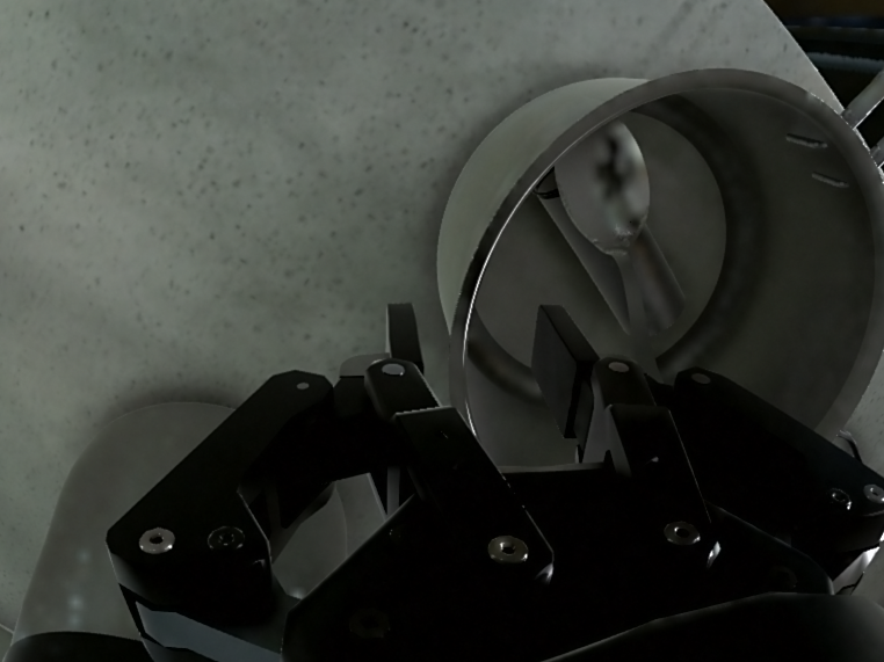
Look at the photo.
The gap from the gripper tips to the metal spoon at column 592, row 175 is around 6.9 cm.
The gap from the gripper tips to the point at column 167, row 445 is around 15.0 cm.
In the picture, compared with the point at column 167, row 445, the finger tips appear higher.
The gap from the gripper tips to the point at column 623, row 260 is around 8.3 cm.
